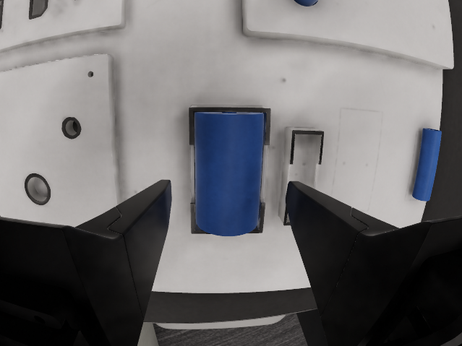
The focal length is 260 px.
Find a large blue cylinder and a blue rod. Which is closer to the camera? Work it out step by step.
Large blue cylinder: pixel (228, 159), depth ~ 11.3 cm
Blue rod: pixel (422, 186), depth ~ 13.6 cm
Depths: 11.3 < 13.6
Answer: large blue cylinder
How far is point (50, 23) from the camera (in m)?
0.12
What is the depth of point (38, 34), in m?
0.12
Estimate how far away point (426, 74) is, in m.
0.13
